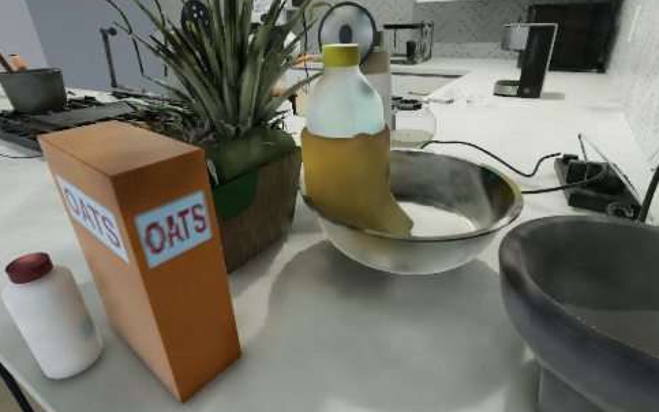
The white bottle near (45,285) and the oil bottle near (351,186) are 289mm apart.
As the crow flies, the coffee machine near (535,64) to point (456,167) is 1038mm.
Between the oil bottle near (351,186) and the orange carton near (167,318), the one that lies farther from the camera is the oil bottle.
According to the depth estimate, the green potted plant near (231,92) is 415mm from the camera.
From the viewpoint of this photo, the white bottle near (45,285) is 301mm away.
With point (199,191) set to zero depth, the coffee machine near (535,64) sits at 1021mm.
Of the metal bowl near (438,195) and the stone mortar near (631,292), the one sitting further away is the metal bowl.
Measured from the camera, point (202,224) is 272mm away.
